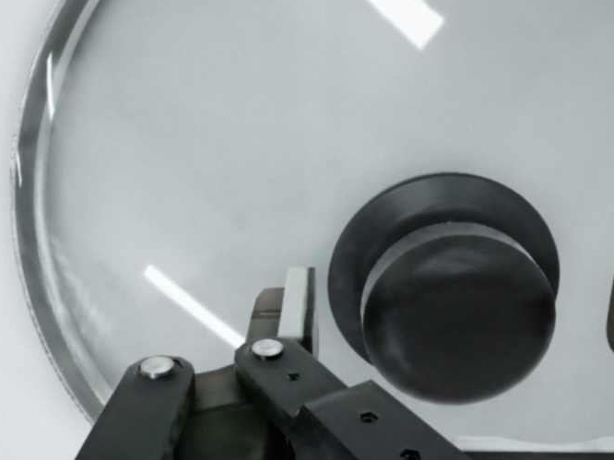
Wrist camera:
distance from the surface at (11, 185) to the surface at (514, 206)? I need it in cm.

13.7 centimeters.

What depth does the camera see the surface at (303, 360) at? I need it in cm.

11.3 centimeters.

Depth of the surface at (514, 206) from the viewer? I need it in cm.

16.3 centimeters.

Which would the camera see as farther away: the surface at (11, 185) or the surface at (242, 447)?

The surface at (11, 185).

How far away does the surface at (430, 256) sit from the point where this was shot? I need it in cm.

14.4 centimeters.

